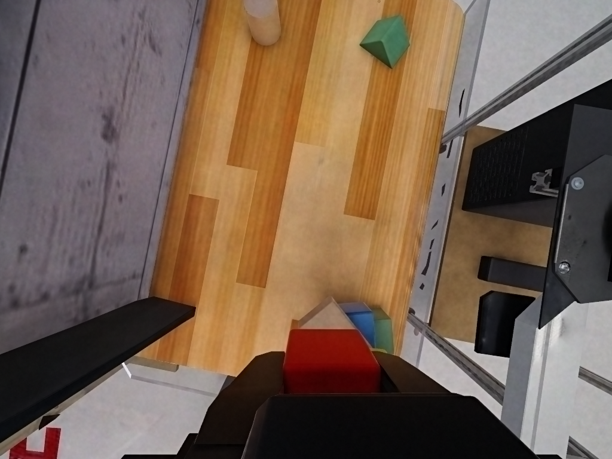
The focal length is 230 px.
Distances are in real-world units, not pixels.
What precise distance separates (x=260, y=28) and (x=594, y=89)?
18.63 inches

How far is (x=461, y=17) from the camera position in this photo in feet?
0.736

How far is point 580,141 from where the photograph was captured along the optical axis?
19.3 centimetres

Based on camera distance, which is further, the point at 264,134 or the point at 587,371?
the point at 587,371

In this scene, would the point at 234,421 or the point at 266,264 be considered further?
the point at 266,264

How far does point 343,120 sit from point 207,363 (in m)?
0.266

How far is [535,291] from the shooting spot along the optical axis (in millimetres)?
585

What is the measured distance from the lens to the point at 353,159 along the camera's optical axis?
224 millimetres

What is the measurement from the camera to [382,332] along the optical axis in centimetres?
19.3

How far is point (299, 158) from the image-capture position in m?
0.224

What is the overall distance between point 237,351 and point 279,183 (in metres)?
0.165

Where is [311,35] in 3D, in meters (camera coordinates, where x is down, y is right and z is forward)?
(-0.186, 0.005, 0.225)

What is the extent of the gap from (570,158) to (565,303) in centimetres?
12.0

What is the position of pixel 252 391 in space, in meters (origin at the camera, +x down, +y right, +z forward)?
(0.043, -0.014, 0.063)

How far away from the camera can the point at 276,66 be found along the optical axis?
22.5 centimetres

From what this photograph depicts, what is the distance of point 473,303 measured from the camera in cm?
58.6

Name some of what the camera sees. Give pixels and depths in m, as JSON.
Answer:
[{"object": "green triangular block", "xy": [386, 33], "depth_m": 0.205}, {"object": "natural wood cylinder", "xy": [259, 21], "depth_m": 0.199}]

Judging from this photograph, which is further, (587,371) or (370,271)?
(587,371)
